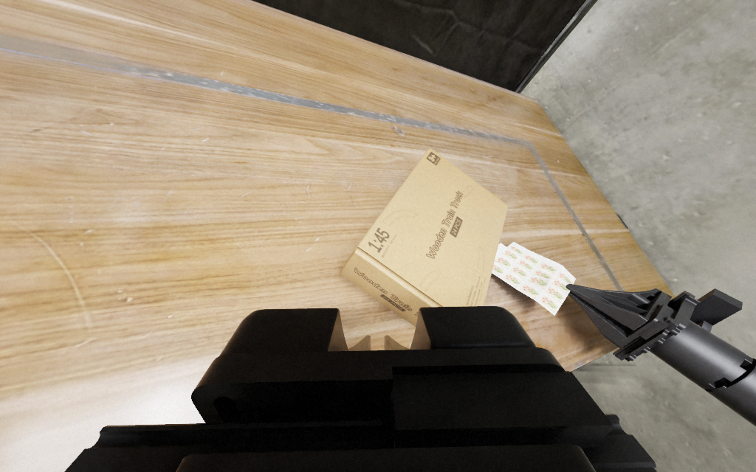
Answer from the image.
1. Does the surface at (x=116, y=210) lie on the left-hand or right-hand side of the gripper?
Left
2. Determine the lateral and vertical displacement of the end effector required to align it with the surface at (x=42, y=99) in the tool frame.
33.6 cm left, 14.7 cm up
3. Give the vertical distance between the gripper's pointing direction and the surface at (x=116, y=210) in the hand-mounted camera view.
5.3 cm up
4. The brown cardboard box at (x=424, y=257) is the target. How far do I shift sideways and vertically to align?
4.9 cm right, 0.3 cm up
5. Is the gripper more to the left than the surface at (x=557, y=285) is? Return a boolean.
True
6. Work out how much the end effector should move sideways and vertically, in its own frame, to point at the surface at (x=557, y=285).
25.8 cm right, 8.2 cm down
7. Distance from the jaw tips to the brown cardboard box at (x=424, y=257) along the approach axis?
9.8 cm
